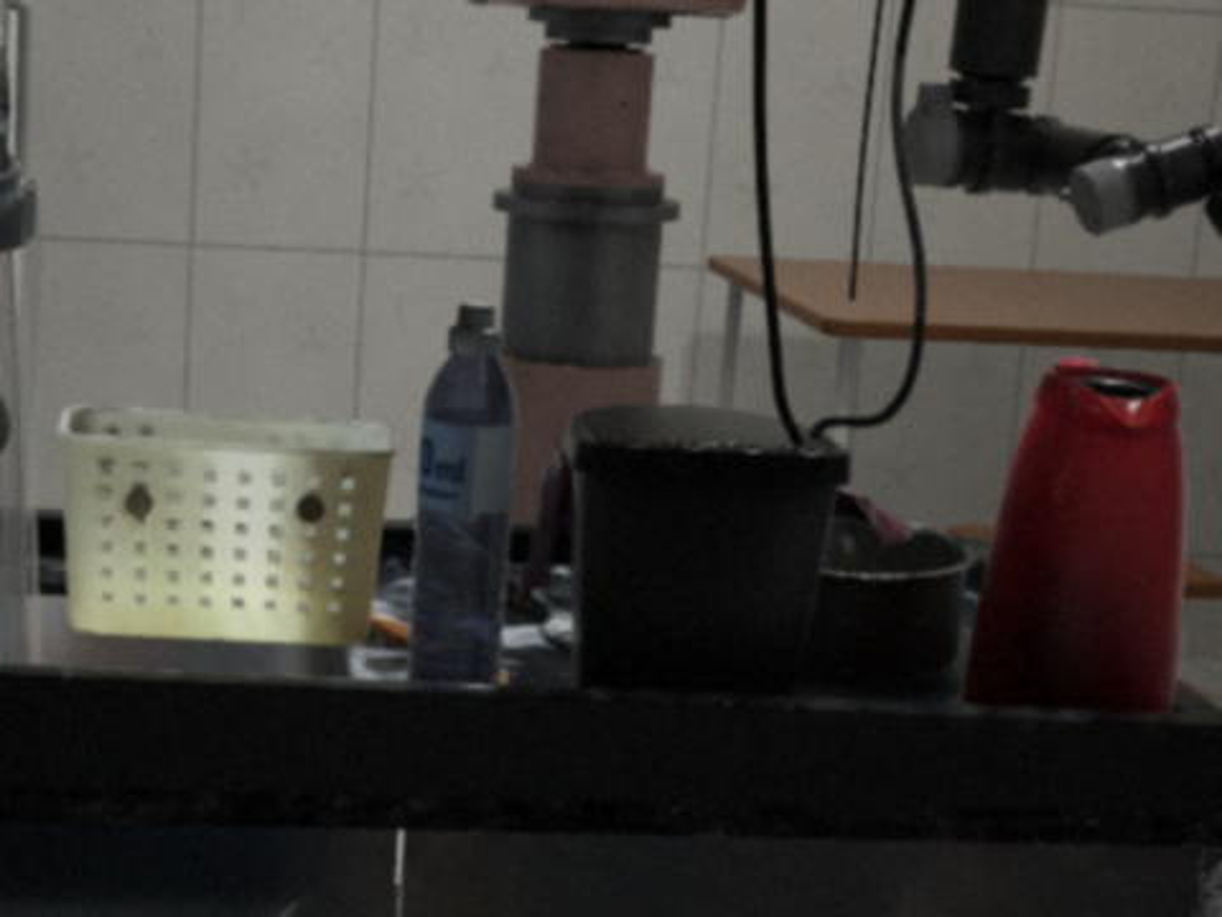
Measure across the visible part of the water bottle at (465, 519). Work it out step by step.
True size ≈ 5.2 cm
Opposite edges: (417, 516), (511, 522)
Size in the image = sqrt((511 - 417)^2 + (522 - 516)^2) = 94 px
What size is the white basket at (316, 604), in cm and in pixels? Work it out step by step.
True size ≈ 16.0 cm
Opposite edges: (63, 518), (381, 536)
Size in the image = sqrt((381 - 63)^2 + (536 - 518)^2) = 319 px
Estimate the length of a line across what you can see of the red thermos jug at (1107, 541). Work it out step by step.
True size ≈ 10.3 cm
Opposite edges: (995, 527), (1186, 551)
Size in the image = sqrt((1186 - 995)^2 + (551 - 527)^2) = 193 px
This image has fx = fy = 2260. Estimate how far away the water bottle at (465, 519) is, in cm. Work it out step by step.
Distance from the camera = focal length * true size / size in the image = 2260 * 5.2 / 94 = 125.0 cm
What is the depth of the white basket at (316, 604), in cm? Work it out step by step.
Distance from the camera = focal length * true size / size in the image = 2260 * 16.0 / 319 = 113.4 cm
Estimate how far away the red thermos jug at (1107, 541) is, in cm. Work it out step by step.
Distance from the camera = focal length * true size / size in the image = 2260 * 10.3 / 193 = 120.6 cm
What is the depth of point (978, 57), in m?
2.05
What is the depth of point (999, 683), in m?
1.27
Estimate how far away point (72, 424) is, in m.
1.19
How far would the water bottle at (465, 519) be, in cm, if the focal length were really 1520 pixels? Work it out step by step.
Distance from the camera = focal length * true size / size in the image = 1520 * 5.2 / 94 = 84.1 cm
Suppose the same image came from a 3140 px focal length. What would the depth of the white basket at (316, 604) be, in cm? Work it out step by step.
Distance from the camera = focal length * true size / size in the image = 3140 * 16.0 / 319 = 157.5 cm
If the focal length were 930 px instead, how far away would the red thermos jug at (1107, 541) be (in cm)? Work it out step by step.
Distance from the camera = focal length * true size / size in the image = 930 * 10.3 / 193 = 49.6 cm
